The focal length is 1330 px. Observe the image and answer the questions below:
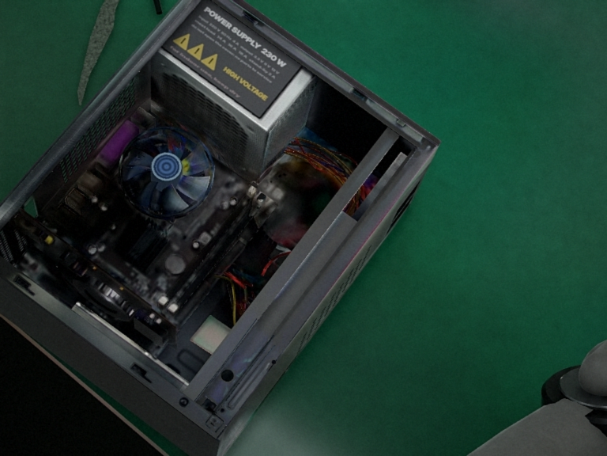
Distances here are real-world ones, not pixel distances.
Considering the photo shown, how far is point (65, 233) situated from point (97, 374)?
0.16m

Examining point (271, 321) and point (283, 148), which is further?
point (283, 148)

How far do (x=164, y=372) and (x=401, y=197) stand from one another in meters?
0.27

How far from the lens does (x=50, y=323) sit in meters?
1.18

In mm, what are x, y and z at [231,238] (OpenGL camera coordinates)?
(-71, -11, -1331)

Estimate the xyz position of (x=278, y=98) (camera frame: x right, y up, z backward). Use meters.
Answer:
(-0.023, 0.119, -1.234)

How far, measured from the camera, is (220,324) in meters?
1.31

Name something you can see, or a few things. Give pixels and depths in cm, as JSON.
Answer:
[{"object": "blue cpu fan cooler", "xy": [155, 172], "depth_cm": 128.7}]

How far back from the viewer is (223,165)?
1360 mm

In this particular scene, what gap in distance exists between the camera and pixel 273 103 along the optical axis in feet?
4.04

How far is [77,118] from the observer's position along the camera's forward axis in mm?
1202

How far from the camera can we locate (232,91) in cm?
123.2

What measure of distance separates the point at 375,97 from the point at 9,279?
0.37 meters

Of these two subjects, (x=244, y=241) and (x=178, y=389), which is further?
(x=244, y=241)

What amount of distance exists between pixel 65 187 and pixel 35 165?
0.12 m

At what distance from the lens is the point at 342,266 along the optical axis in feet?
3.89

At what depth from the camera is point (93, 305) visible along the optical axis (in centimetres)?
130.1

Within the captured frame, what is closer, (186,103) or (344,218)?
(344,218)
